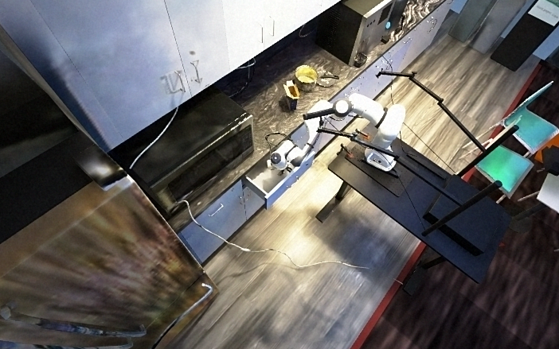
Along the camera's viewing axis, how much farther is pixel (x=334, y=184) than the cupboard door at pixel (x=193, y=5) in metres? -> 1.62
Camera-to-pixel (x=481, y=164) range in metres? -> 2.50
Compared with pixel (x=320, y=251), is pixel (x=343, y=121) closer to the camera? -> No.
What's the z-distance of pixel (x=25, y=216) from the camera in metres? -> 0.74
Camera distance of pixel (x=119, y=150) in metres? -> 1.50
